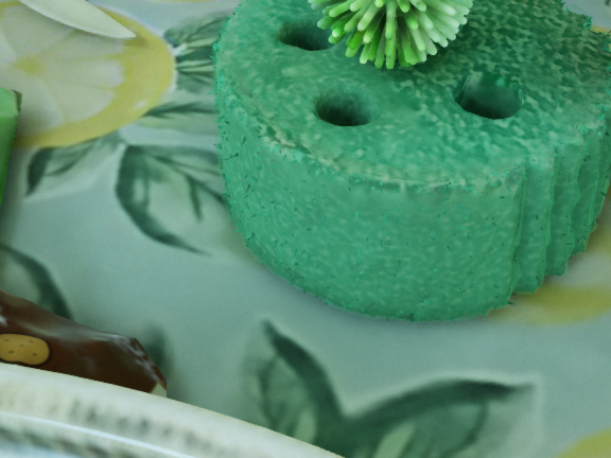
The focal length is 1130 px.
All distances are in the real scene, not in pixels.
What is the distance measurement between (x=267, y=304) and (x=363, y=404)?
34mm

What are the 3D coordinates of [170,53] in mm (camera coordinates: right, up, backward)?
(-39, 51, -328)

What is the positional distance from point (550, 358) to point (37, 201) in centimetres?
12.6

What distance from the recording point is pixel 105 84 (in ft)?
1.034

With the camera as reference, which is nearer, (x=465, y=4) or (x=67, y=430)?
(x=67, y=430)

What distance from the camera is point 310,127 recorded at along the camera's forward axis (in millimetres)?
239

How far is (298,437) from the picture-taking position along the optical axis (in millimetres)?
222

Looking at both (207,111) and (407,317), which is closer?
(407,317)

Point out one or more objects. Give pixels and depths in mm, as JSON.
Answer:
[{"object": "white plastic knife", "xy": [81, 15], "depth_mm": 338}]

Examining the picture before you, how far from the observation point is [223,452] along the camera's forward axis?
5.18 inches

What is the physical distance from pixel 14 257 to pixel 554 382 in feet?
0.405

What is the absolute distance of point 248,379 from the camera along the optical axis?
0.765 feet

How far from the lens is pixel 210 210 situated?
0.273 metres

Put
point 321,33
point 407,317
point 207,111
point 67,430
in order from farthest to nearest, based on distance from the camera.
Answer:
point 207,111, point 321,33, point 407,317, point 67,430

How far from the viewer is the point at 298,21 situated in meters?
0.274

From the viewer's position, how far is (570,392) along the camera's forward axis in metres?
0.234

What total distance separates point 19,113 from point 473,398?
140 millimetres

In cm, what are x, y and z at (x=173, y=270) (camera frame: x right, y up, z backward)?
(-3.0, -1.0, -25.6)
